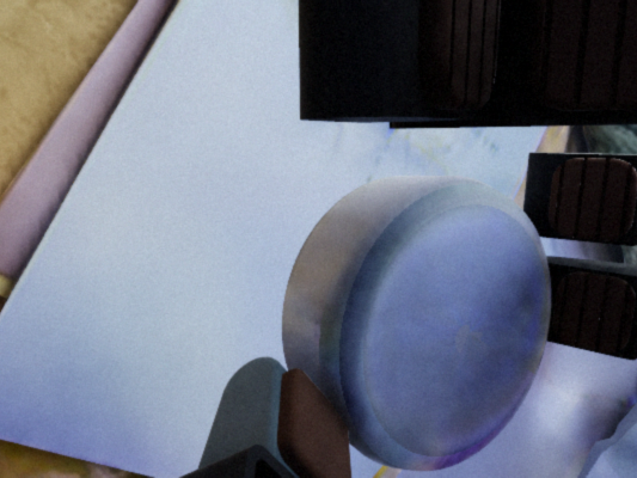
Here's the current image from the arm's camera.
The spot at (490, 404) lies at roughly 11.0 cm from the camera.
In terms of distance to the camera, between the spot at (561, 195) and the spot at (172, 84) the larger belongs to the spot at (172, 84).
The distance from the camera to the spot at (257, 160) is 21.0 cm.
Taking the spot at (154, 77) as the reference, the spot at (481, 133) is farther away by 9.6 cm.
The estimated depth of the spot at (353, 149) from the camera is 23.7 cm.
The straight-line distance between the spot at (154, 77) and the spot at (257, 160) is 5.2 cm.
